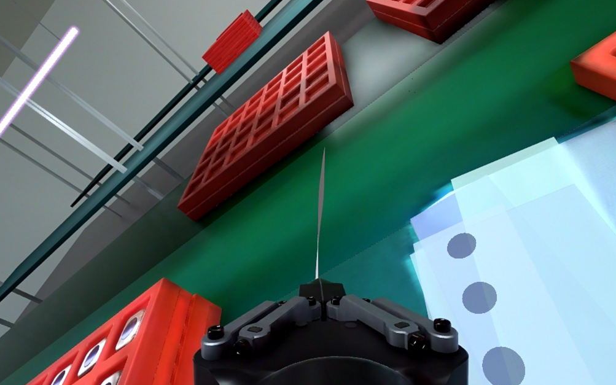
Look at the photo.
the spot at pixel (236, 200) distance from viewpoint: 72.3 centimetres
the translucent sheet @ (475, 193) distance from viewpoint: 31.1 centimetres
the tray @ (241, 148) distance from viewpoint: 77.5 centimetres
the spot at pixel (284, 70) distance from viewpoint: 96.0 centimetres
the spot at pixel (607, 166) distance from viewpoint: 25.2 centimetres
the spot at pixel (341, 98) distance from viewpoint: 61.8 centimetres
